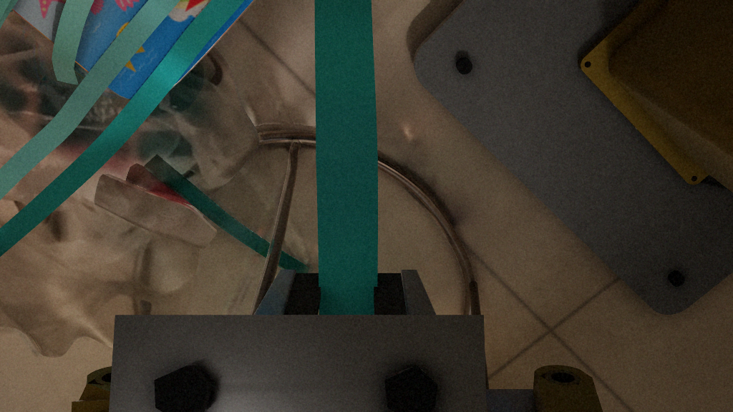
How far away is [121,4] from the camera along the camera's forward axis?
49.3 centimetres

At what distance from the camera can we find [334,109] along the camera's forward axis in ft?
0.634

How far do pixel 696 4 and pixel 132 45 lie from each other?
502 mm

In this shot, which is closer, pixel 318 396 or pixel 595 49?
pixel 318 396

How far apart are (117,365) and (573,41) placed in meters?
0.774

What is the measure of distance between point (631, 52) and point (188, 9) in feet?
1.445

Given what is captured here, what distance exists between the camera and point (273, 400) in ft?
0.178

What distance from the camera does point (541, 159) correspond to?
819 mm

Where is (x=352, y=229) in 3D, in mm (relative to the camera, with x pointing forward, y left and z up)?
(192, 4, -6)

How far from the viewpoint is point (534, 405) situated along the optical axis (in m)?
0.131

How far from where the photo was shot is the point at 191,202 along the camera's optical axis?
2.481ft

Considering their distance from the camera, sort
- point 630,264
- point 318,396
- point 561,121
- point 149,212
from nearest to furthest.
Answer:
point 318,396
point 149,212
point 561,121
point 630,264

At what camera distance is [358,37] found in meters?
0.202

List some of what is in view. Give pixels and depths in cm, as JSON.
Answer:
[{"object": "light blue strip", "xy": [109, 66], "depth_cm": 50.6}, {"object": "metal stool", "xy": [262, 285], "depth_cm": 56.1}, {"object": "teal strip", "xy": [346, 138], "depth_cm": 19.0}]

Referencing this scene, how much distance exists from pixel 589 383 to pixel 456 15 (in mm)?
672

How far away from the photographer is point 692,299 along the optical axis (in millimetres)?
886

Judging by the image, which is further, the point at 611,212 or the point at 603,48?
the point at 611,212

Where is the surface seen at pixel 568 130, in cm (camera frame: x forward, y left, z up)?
(80.7, -21.6, 8.1)
